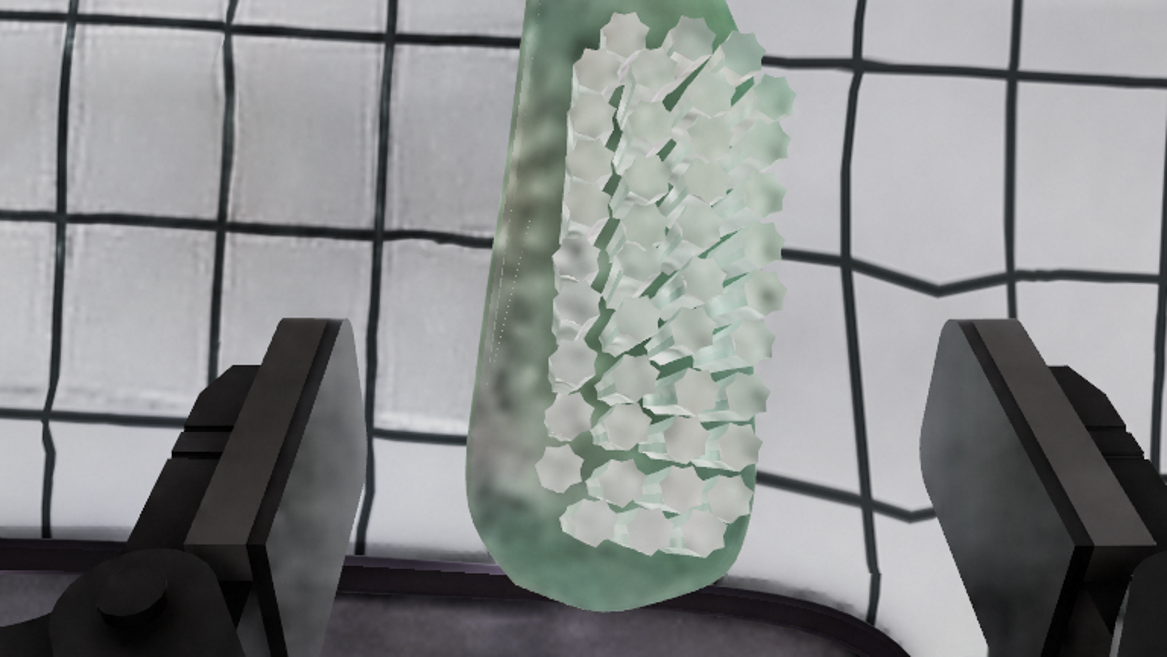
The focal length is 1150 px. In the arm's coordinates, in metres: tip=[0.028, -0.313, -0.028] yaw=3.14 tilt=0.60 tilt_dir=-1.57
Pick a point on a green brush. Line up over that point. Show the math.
Green brush: pixel (611, 215)
Spot straight below the gripper: (641, 388)
Error right in the image ≈ -0.004 m
Error up in the image ≈ 0.021 m
Image right, in the arm's axes = (cos(yaw), sin(yaw)) = (cos(3.14), sin(3.14)) = (-1.000, 0.002)
Image up, in the arm's axes = (-sin(yaw), cos(yaw)) = (-0.002, -1.000)
Move = error right × image right + error up × image up = -0.004 × (-1.000, 0.002) + 0.021 × (-0.002, -1.000) = (0.004, -0.021) m
New position = tip + move = (0.028, -0.313) + (0.004, -0.021) = (0.032, -0.334) m
Length of the move = √(0.004² + (-0.021)²) = 0.021 m
Lined up to begin with (within 0.02 m)? 0.021 ≥ 0.02, so no
